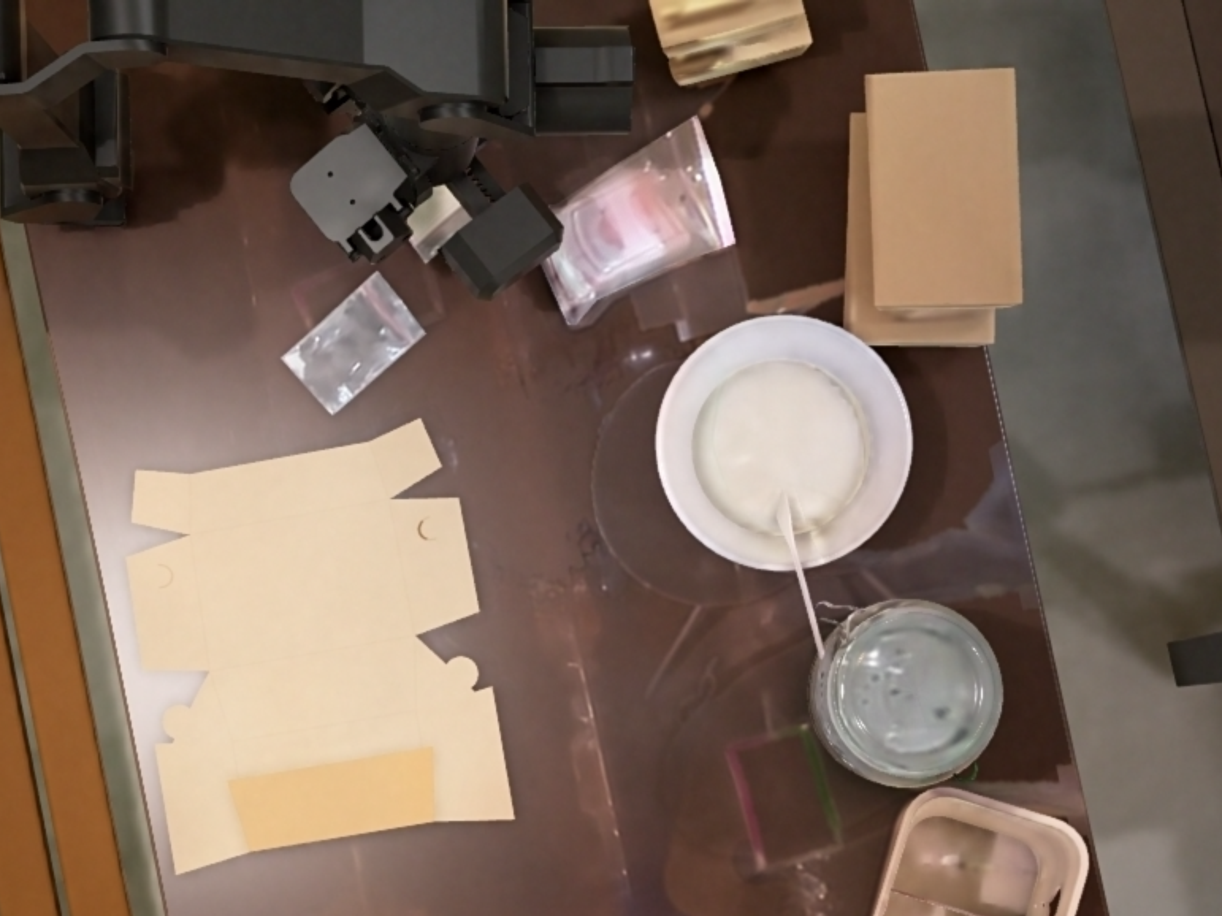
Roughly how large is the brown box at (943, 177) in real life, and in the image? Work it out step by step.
Real span ≈ 13.3 cm
Opposite edges: (939, 71), (949, 308)
Span in the image = √((949 − 939)² + (308 − 71)²) = 237 px
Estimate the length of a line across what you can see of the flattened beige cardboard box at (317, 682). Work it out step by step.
Real span ≈ 23.2 cm
Opposite edges: (280, 458), (343, 836)
Span in the image = √((343 − 280)² + (836 − 458)²) = 383 px
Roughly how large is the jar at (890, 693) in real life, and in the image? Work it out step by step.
Real span ≈ 11.3 cm
Opposite edges: (807, 693), (1003, 693)
Span in the image = 1003 − 807 = 196 px
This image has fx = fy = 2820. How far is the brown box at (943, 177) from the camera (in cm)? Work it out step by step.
Distance from the camera = focal length × real span ÷ span in the image = 2820 × 13.3 ÷ 237 = 158.3 cm
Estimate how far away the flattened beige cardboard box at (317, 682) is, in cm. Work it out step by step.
Distance from the camera = focal length × real span ÷ span in the image = 2820 × 23.2 ÷ 383 = 170.8 cm
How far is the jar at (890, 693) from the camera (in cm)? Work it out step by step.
Distance from the camera = focal length × real span ÷ span in the image = 2820 × 11.3 ÷ 196 = 162.6 cm
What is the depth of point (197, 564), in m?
1.71
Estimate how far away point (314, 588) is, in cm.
170.1
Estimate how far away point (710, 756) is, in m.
1.67
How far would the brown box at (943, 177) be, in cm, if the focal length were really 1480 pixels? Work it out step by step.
Distance from the camera = focal length × real span ÷ span in the image = 1480 × 13.3 ÷ 237 = 83.1 cm
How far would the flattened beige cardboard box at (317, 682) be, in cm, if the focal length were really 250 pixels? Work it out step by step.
Distance from the camera = focal length × real span ÷ span in the image = 250 × 23.2 ÷ 383 = 15.1 cm
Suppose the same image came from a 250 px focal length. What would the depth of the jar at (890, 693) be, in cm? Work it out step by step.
Distance from the camera = focal length × real span ÷ span in the image = 250 × 11.3 ÷ 196 = 14.4 cm
